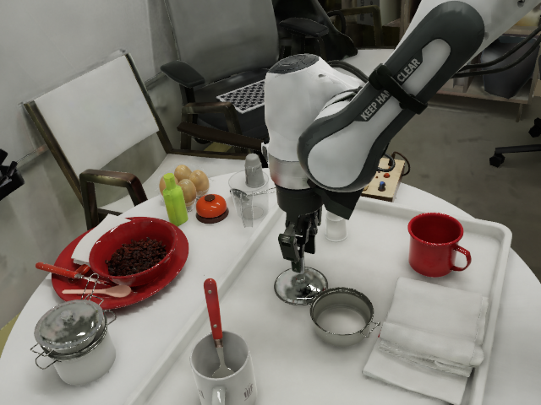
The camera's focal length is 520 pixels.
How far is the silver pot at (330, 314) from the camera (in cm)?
85.2
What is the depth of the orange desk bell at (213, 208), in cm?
108.9
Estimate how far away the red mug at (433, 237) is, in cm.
91.2
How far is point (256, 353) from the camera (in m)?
0.81
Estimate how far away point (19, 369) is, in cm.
82.8
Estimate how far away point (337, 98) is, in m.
0.66
